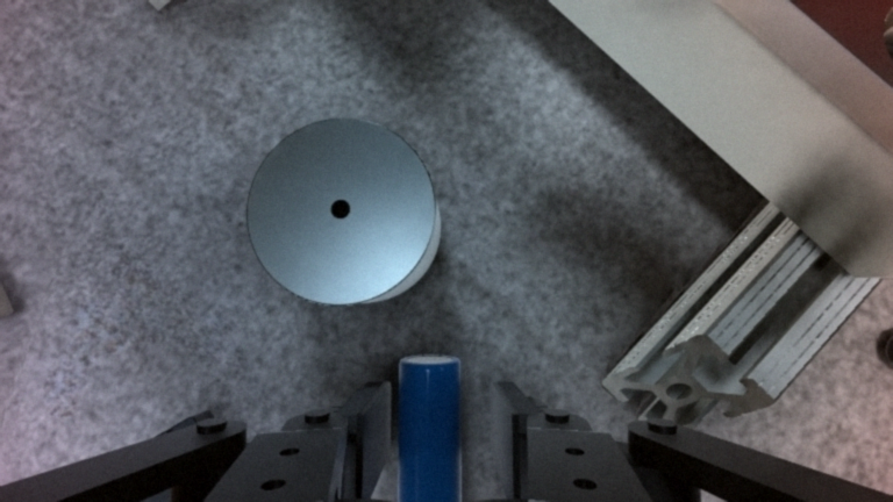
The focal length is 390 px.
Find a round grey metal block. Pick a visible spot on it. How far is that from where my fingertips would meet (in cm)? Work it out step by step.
Where the fingertips would meet: at (440, 421), depth ≈ 11.6 cm
Round grey metal block: at (363, 209), depth ≈ 10.0 cm
Ahead = object depth − fingertip depth = 10.0 − 11.6 = -1.6 cm
Right of the fingertips ≈ -1.9 cm
Down from the fingertips ≈ -6.1 cm
Distance = √(ahead² + right² + down²) = √((-1.6)² + (-1.9)² + (-6.1)²) = 6.6 cm
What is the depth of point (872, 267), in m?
0.092
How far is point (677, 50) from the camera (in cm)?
8.9
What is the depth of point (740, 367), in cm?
10.5
